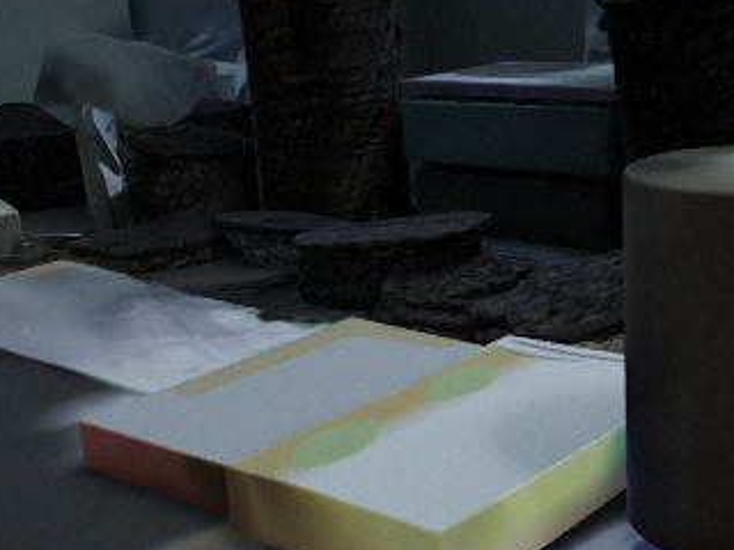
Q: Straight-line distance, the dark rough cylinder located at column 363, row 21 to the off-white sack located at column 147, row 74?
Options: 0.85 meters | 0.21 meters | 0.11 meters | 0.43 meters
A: 0.43 meters
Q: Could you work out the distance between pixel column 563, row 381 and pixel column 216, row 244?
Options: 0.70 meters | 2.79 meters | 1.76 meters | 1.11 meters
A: 0.70 meters
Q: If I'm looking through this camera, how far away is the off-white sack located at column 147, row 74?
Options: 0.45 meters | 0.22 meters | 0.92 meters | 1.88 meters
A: 1.88 meters
